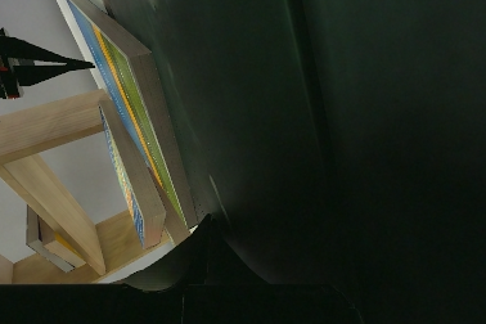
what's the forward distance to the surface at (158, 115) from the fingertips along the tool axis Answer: It's 2.8 centimeters.
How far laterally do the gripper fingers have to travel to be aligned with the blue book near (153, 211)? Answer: 7.7 centimeters to the left.
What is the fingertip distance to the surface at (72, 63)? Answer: That's about 27.0 centimeters.
